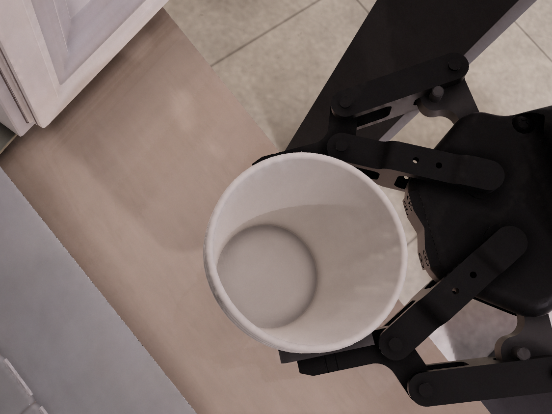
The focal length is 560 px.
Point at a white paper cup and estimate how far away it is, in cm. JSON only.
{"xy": [321, 264], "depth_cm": 27.6}
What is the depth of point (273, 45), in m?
1.452
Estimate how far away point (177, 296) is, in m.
0.356
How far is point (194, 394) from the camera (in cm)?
33.9
